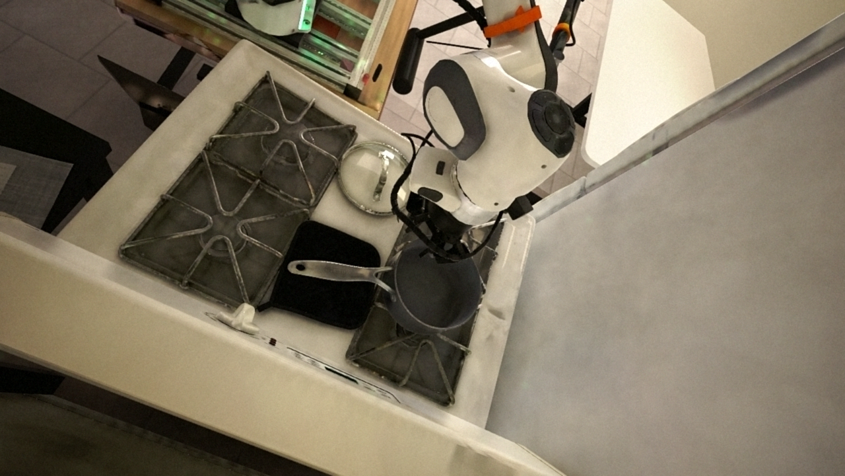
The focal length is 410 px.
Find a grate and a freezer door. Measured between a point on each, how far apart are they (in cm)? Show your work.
Grate: at (236, 105), depth ≈ 76.3 cm
Freezer door: at (799, 58), depth ≈ 58.6 cm
Difference across the image ≈ 88.5 cm
Depth difference = 76.3 − 58.6 = 17.7 cm
Distance = √(difference across the image² + depth difference²) = √(88.5² + 17.7²) = 90.3 cm
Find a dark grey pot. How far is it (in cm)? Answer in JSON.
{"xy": [405, 290], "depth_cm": 76.4}
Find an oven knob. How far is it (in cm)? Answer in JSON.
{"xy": [239, 320], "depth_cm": 44.7}
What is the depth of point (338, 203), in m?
0.810
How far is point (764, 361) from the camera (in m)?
0.434
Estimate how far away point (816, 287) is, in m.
0.425
